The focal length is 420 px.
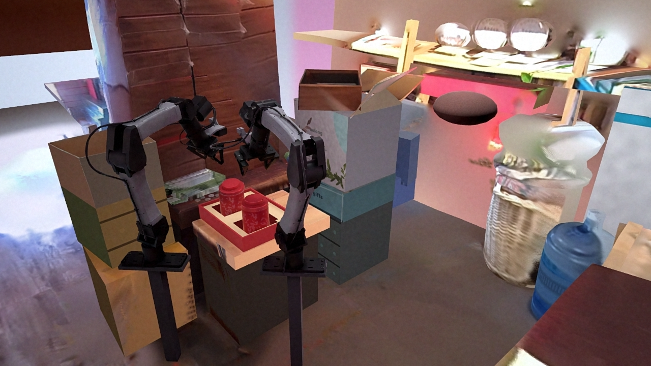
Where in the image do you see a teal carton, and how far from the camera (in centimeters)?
(333,200), 182.4 centimeters

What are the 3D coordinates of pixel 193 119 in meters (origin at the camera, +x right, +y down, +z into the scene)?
(-0.434, -0.208, 1.392)

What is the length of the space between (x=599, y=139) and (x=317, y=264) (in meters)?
1.227

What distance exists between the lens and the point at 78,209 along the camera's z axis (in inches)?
60.03

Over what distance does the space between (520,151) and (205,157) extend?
1.244m

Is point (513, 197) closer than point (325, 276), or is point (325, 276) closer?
point (325, 276)

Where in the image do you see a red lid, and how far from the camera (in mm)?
[237,187], 1595 mm

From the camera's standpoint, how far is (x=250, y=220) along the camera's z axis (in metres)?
1.478

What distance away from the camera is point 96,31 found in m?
1.686

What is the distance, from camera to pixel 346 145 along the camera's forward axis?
1.690 meters

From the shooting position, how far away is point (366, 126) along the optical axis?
172.6cm

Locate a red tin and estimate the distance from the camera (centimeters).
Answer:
[253, 220], 147.6 centimeters

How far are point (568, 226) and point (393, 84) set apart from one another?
0.938 meters

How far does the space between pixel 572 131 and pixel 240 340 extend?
1.527 meters

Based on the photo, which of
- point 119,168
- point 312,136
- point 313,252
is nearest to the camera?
point 312,136

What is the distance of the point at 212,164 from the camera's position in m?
1.896

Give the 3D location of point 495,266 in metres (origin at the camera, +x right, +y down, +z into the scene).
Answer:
(0.803, 0.395, 1.999)

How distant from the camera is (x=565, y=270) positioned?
1.611 m

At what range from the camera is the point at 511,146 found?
174.4cm

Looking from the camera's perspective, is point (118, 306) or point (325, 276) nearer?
point (325, 276)

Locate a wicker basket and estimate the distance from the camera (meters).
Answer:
(520,194), 1.766 meters

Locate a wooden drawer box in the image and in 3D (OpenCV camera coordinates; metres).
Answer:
(312, 91), at (-0.050, -0.357, 1.648)
